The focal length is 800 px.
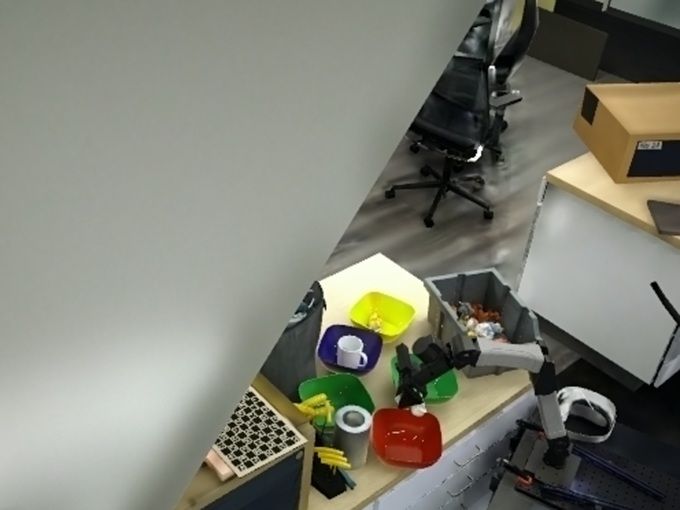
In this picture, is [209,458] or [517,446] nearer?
[209,458]

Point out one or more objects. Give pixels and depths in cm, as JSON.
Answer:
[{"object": "yellow bowl", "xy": [391, 331], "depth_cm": 276.7}, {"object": "drawer", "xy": [410, 487], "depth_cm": 234.8}, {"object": "white headgear", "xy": [577, 402], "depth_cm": 261.4}, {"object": "red bowl", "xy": [410, 448], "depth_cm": 234.3}]

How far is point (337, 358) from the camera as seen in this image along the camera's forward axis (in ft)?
8.47

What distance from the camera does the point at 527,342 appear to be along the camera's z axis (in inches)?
104.81

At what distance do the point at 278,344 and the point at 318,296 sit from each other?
258 millimetres

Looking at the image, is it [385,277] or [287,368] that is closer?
[287,368]

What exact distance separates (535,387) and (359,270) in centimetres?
99.5

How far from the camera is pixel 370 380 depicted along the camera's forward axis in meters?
2.57

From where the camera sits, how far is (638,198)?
367.1 centimetres

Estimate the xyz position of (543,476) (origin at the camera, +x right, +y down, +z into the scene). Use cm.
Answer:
(60.3, 65.7, 241.1)

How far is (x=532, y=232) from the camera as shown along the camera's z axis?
158.30 inches

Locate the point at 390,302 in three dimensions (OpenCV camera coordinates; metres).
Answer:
(0.174, 0.165, 2.804)

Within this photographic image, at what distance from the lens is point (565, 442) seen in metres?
2.37

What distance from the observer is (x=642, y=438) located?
2.63 metres

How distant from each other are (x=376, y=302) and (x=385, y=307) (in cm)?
3.9

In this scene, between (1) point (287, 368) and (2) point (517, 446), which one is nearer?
(1) point (287, 368)

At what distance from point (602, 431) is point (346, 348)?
0.86m

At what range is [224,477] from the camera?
5.856 feet
